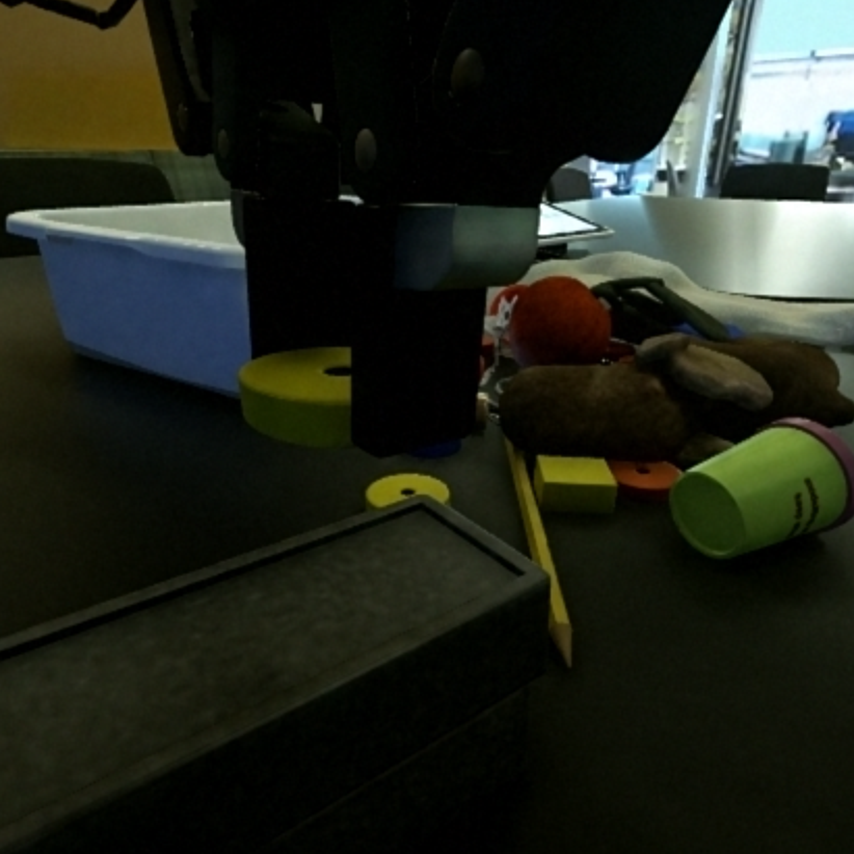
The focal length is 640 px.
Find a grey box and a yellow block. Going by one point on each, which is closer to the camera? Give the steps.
Grey box: at (354, 834), depth ≈ 12.7 cm
Yellow block: at (557, 493), depth ≈ 27.6 cm
Compare the depths: 12.7 < 27.6
Closer: grey box
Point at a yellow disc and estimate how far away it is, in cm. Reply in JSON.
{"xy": [277, 406], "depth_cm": 10.2}
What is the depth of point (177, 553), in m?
0.249
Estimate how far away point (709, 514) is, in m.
0.245
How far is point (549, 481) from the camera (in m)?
0.275
